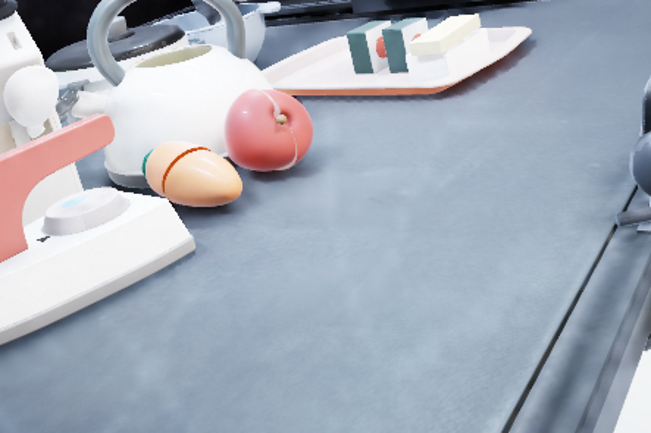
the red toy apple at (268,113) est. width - 5.3 cm
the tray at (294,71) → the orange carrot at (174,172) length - 29.1 cm
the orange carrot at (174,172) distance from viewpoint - 47.9 cm
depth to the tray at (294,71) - 76.2 cm
